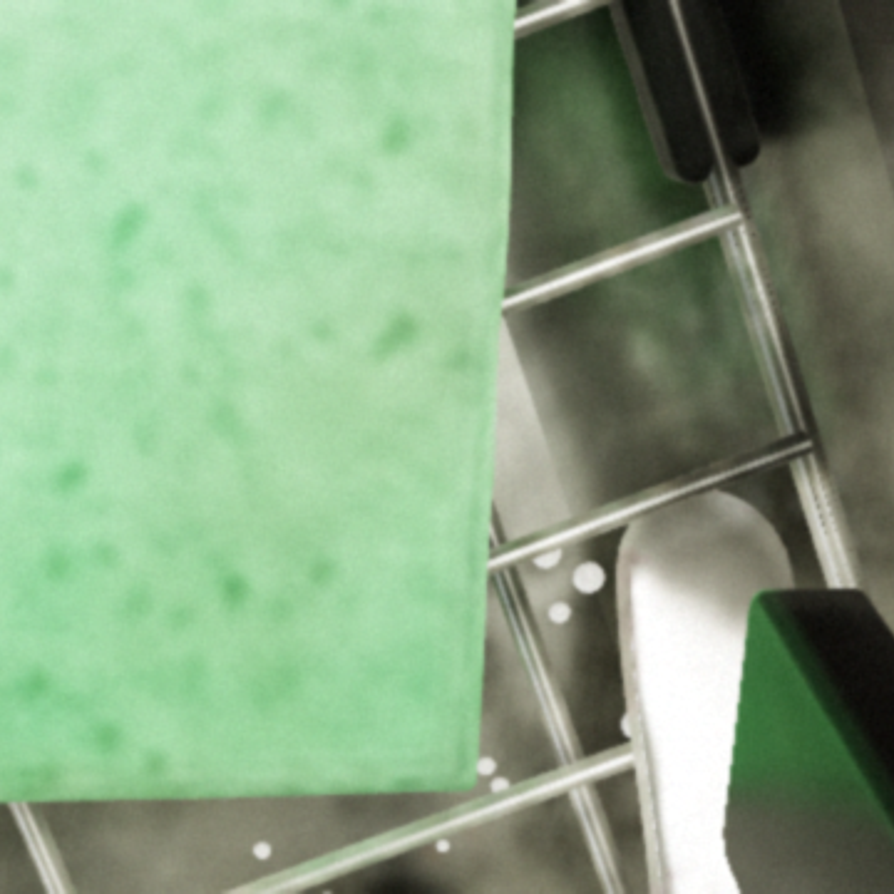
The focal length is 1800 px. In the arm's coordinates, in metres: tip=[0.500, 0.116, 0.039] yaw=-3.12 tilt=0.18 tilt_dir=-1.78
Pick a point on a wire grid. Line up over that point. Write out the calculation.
Wire grid: at (699, 83)
Where the gripper would land: (131, 480)
Gap right in the image ≈ 0.060 m
Gap up in the image ≈ 0.039 m
Image right, in the arm's axes = (cos(yaw), sin(yaw)) = (cos(-3.12), sin(-3.12)) = (-1.000, -0.022)
Image up, in the arm's axes = (-sin(yaw), cos(yaw)) = (0.022, -1.000)
Move = gap right × image right + gap up × image up = 0.060 × (-1.000, -0.022) + 0.039 × (0.022, -1.000) = (-0.059, -0.040) m
Goal = tip + move = (0.500, 0.116) + (-0.059, -0.040) = (0.441, 0.076) m
Length of the move = √((-0.059)² + (-0.040)²) = 0.071 m
Lined up before moving (within 0.02 m)? 0.071 ≥ 0.02, so no
